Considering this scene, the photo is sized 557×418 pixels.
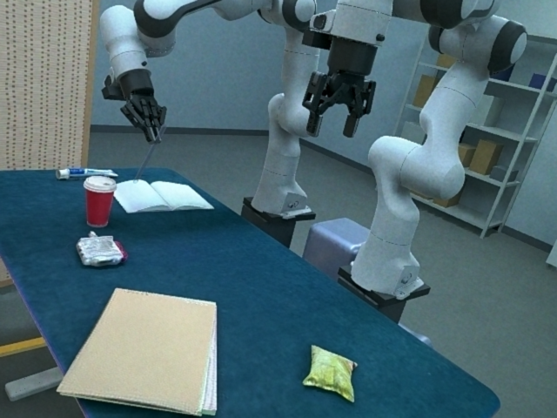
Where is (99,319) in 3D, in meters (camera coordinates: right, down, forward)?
(-0.332, 0.205, 0.850)

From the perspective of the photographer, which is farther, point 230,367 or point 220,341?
point 220,341

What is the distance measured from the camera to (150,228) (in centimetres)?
128.4

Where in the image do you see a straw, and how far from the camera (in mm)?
(140, 171), 1163 mm

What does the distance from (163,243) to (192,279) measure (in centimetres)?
18.8

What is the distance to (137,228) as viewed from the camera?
126.6 cm

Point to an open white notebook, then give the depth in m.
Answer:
[137, 200], 1.411 m

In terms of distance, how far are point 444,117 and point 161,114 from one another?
69.4 cm

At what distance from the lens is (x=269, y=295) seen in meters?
1.096

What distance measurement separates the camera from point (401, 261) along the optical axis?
3.876ft

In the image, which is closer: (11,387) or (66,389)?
(66,389)

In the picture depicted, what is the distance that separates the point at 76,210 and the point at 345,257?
80.5 cm

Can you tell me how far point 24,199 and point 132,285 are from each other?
0.508 meters

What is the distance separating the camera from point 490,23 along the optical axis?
1006 millimetres

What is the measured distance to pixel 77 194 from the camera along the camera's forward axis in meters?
1.387

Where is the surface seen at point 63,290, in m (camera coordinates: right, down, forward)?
(-0.442, 0.167, 0.938)

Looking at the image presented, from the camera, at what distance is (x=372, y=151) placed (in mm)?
1178

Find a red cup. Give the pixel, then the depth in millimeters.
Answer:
(95, 208), 1194 millimeters

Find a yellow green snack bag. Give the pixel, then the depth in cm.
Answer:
(331, 373), 84.8 cm

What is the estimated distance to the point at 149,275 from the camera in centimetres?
106.0

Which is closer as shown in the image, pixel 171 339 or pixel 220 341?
pixel 171 339
